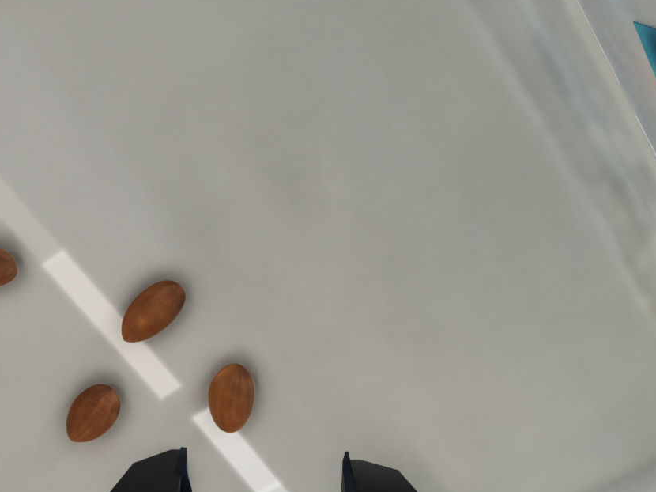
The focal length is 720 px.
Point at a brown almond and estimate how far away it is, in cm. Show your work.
Location: (231, 380)
Endpoints: (207, 397), (255, 397)
Apparent size = 255 - 207 = 48 px
Actual size ≈ 1.2 cm
Depth = focal length × actual size / apparent size = 720 × 1.2 / 48 = 18.0 cm
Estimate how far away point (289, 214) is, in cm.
16.7
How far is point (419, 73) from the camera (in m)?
0.155
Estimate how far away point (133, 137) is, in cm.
16.1
